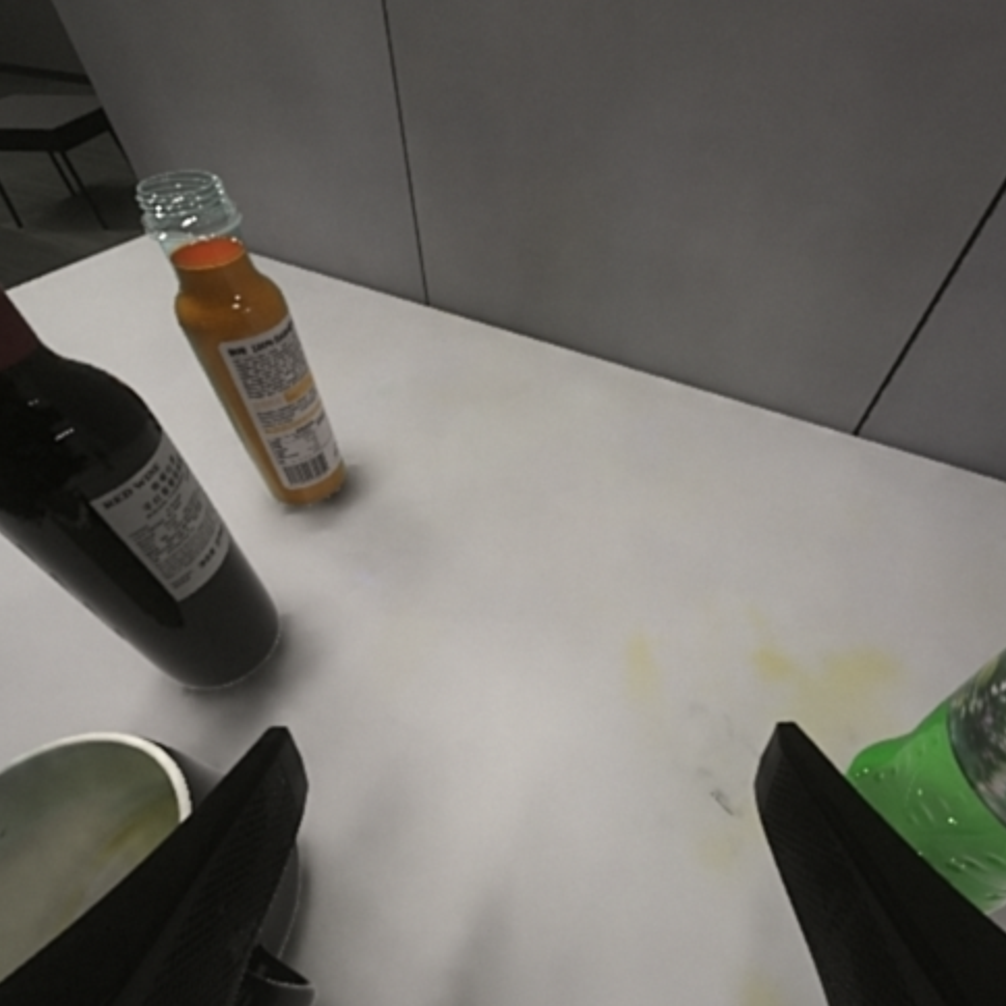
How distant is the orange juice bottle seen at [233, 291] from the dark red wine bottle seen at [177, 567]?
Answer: 5.5 inches
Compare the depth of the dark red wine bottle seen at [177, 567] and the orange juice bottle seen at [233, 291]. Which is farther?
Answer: the orange juice bottle
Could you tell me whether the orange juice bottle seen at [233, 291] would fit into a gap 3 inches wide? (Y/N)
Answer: Y
